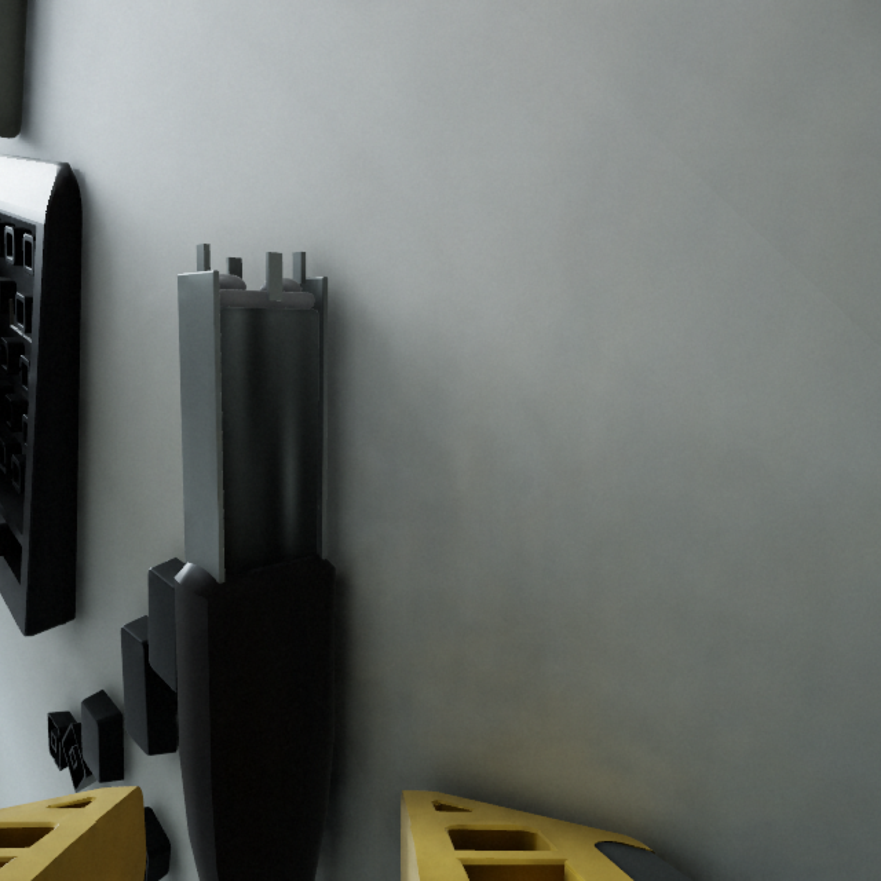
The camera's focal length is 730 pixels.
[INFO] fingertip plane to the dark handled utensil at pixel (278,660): 0.008 m.
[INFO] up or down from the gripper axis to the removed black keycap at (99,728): Down.
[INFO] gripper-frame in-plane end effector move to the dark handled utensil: 0.000 m to the right, then 0.024 m up.
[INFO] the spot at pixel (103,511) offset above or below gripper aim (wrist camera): 0.025 m up.
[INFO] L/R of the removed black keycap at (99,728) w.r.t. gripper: Left.
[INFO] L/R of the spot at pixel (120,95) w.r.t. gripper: Left.
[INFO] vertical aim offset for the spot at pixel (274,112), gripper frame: 0.113 m up.
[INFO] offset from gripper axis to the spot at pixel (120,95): 0.044 m to the left, then 0.134 m up.
